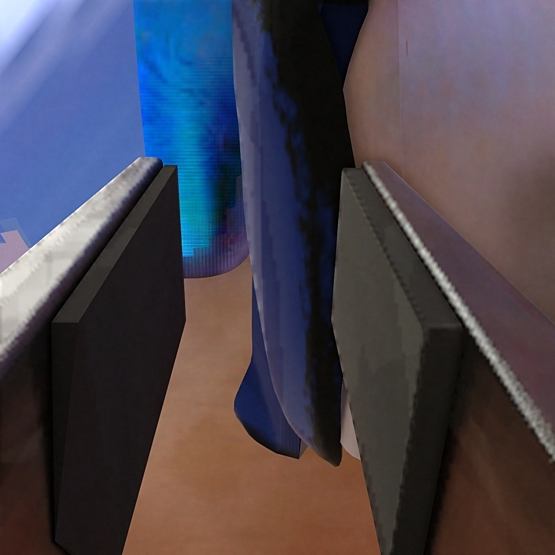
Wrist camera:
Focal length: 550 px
side offset from the jaws to pixel <217, 78>:
left: 14 mm
fingertip offset to pixel <157, 140>:
left: 33 mm / up: 1 mm / forward: 86 mm
pixel <214, 155> left or right of hand:
left
up-down alignment to pixel <217, 78>, tool frame:
up: 19 mm
